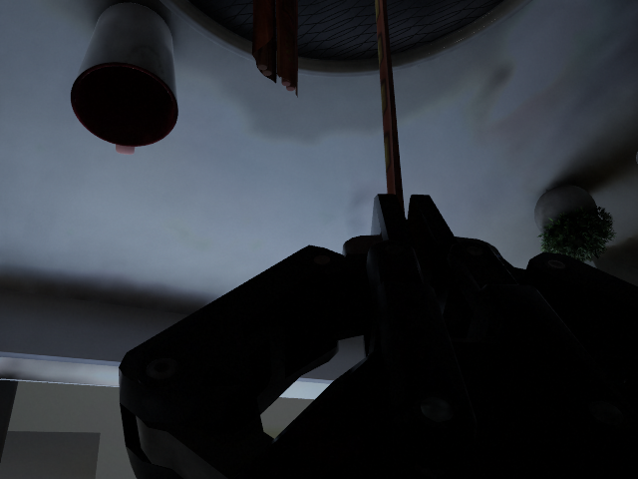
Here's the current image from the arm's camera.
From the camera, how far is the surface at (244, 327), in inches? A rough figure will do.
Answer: Looks like 4 in.
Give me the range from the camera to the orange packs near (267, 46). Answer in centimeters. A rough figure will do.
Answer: It's roughly 26 cm from the lens.
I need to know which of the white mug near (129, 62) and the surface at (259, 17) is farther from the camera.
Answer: The white mug near (129, 62), it's more distant.
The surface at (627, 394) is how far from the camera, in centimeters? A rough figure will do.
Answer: Its depth is about 9 cm.
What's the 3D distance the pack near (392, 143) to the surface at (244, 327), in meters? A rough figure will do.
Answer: ~0.10 m
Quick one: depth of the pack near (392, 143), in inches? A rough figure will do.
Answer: 7 in.
